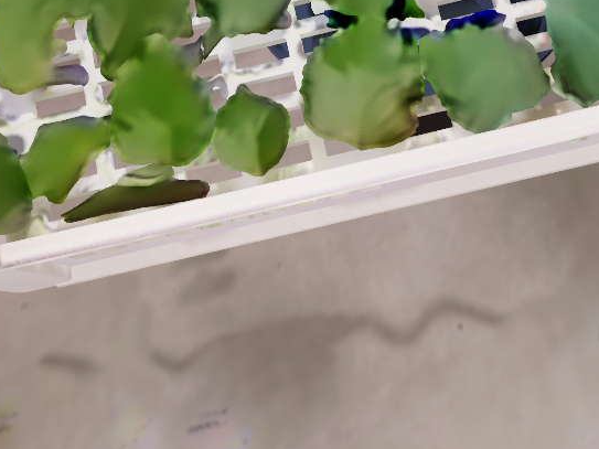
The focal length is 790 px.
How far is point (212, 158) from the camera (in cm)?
47.6
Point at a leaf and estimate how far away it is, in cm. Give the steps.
Location: (463, 67)
Edge pixels: (436, 95), (529, 41)
Size in pixels = √((529 - 436)² + (95 - 41)²) = 108 px
Actual size ≈ 6.3 cm
Distance = focal length × actual size / size in pixels = 790 × 6.3 / 108 = 46.1 cm
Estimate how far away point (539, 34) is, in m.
0.476
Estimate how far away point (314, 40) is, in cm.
72.4
